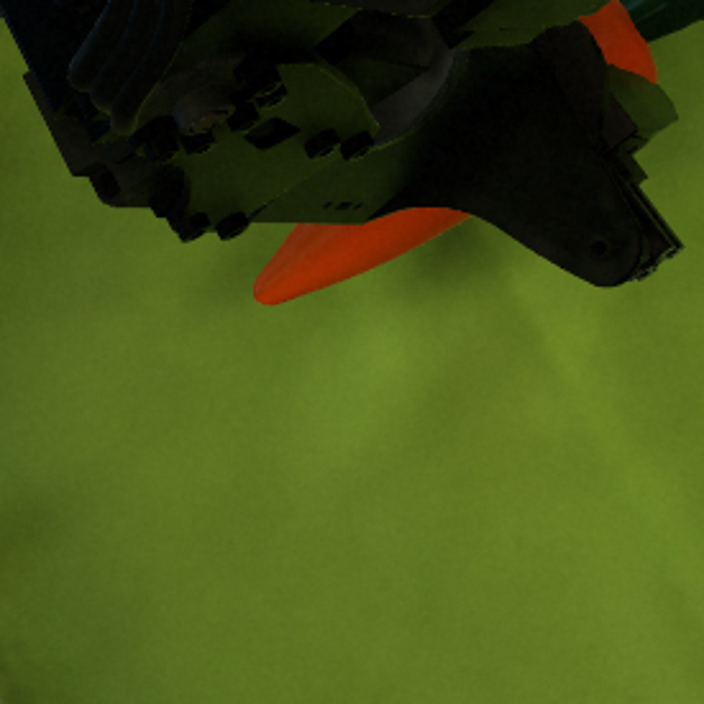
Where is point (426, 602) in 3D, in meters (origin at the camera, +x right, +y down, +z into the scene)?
(0.016, 0.055, 0.424)

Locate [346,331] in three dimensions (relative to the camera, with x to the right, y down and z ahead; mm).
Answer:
(-1, -5, 432)

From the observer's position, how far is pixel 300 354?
0.43 meters

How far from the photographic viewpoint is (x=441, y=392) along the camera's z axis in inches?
16.80

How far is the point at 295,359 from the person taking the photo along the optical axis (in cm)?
43.3

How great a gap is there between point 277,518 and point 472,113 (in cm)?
13.9

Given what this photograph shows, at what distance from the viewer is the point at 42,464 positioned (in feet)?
1.45

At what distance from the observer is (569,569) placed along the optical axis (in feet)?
1.37

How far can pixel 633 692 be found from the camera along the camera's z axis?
41.4 centimetres

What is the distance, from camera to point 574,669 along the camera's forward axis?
1.368 feet

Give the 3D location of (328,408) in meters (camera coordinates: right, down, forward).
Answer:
(-0.005, 0.012, 0.431)

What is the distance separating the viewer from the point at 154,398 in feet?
1.44

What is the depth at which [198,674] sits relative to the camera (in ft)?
1.42
